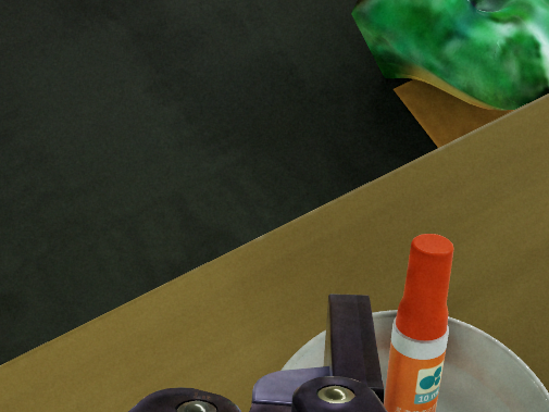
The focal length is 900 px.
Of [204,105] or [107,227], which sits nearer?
[107,227]

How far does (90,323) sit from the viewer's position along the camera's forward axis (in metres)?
0.372

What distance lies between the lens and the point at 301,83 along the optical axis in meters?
1.347

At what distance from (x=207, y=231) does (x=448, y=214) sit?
85.1 centimetres

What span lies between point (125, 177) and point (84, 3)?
0.331m

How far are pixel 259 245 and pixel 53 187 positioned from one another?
928mm

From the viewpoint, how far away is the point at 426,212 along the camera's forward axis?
0.396 meters

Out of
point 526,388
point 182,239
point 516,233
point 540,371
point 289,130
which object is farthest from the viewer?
point 289,130

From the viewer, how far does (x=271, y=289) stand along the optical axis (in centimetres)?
37.9

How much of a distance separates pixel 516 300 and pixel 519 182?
2.31 inches

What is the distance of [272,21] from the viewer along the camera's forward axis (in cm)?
140.5

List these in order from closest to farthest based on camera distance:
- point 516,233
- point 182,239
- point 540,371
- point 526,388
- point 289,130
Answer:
point 526,388 < point 540,371 < point 516,233 < point 182,239 < point 289,130

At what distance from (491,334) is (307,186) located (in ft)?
2.944

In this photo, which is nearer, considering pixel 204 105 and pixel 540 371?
pixel 540 371

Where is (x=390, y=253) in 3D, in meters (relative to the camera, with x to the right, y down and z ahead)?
(0.050, 0.021, 0.387)

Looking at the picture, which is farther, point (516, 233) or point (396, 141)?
point (396, 141)

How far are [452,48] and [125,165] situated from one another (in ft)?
1.583

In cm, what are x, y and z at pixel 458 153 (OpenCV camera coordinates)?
(8.5, -2.4, 41.1)

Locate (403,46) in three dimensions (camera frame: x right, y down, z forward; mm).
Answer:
(171, -211, 1180)

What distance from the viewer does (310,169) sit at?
1.275m

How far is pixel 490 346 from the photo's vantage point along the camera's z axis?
26.9 cm

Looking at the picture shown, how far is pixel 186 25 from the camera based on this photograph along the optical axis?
1403mm

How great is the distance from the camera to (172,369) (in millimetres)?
362
